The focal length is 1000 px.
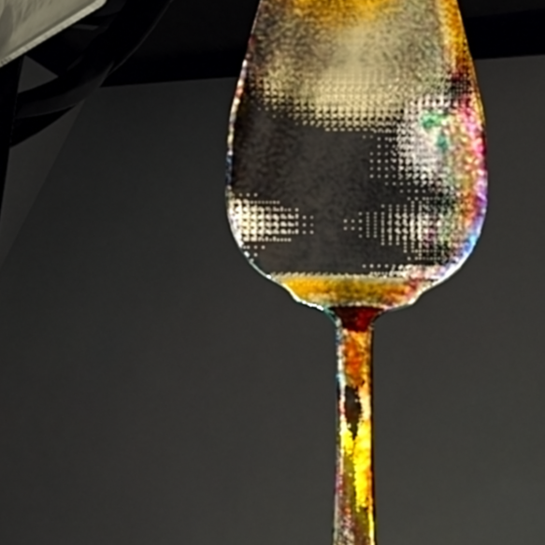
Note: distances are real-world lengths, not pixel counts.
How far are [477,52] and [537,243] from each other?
19.93 inches

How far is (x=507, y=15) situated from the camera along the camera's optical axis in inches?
76.99

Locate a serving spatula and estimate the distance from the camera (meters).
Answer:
(366, 66), 0.190 meters

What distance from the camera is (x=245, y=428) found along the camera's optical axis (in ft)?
6.521

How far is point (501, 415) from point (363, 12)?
1424mm

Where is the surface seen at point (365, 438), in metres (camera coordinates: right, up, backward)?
(0.015, -0.026, -0.156)

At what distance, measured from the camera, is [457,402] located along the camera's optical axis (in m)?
1.625

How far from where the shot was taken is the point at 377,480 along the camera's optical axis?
5.506 ft

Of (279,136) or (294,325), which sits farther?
(294,325)

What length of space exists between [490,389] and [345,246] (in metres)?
1.462

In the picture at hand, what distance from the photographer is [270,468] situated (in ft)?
6.177

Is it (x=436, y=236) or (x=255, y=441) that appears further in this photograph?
(x=255, y=441)

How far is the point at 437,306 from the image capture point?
5.750ft

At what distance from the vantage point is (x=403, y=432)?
1.682m

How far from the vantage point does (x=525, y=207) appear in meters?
1.704

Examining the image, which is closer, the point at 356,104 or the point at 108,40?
the point at 356,104

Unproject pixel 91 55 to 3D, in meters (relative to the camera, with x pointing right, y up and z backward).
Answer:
(-0.211, 0.253, -1.189)

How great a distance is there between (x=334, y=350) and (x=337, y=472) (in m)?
1.753
